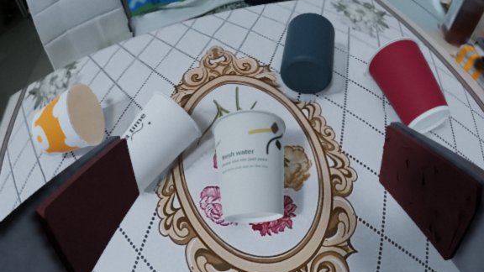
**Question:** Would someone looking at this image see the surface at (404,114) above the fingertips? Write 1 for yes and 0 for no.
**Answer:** 1

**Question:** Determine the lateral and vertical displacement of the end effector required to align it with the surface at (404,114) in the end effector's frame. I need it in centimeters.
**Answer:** right by 18.0 and down by 3.0

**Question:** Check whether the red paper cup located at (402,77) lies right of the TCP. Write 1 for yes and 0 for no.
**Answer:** 1

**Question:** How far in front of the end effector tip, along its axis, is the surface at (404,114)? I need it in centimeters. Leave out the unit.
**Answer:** 18.5

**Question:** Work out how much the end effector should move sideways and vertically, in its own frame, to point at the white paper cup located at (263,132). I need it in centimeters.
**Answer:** right by 0.8 and down by 3.4

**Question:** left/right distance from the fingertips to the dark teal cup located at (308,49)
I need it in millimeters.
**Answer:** right by 66

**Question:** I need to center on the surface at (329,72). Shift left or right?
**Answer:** right

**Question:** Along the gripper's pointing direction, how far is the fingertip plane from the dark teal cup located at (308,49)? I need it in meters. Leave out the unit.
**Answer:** 0.224

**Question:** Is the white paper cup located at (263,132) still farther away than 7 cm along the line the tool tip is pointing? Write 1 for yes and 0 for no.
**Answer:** 1

